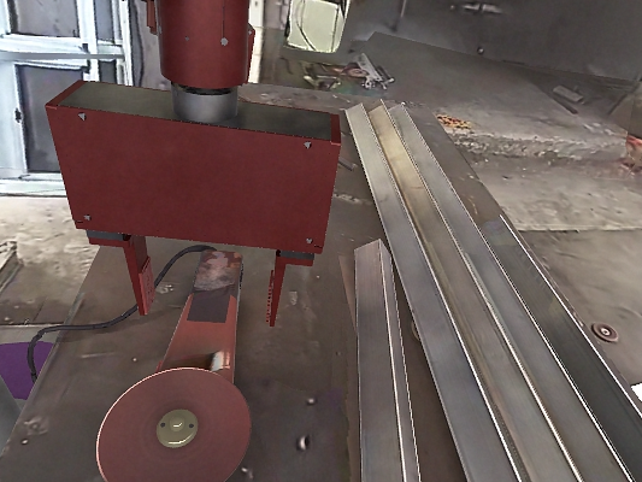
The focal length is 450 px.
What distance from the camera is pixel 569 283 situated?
1947mm

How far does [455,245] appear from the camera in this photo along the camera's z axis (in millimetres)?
643

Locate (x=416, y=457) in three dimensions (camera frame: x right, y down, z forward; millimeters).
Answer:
(88, 200, 413)

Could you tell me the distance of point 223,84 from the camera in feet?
0.779

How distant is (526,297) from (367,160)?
0.400 metres

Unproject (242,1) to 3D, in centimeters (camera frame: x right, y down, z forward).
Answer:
(-3.9, -11.9, 22.2)

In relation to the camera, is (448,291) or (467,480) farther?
(448,291)

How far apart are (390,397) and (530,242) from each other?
6.511ft

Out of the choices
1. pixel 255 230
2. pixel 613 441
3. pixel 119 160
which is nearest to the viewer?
pixel 119 160

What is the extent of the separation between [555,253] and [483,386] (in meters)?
1.895

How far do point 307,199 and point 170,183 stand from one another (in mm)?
83

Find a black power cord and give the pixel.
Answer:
(66, 327)

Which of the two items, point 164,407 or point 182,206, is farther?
point 164,407

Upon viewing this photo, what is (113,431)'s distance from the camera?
1.060 feet

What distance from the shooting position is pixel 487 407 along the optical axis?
44.1cm

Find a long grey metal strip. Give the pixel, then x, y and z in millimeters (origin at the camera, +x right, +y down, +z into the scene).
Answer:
(393, 464), at (63, 194, 386)

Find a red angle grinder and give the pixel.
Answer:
(176,434)

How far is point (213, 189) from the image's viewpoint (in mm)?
273

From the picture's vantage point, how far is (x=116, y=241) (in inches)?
11.84

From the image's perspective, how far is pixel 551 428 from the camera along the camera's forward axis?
16.61 inches
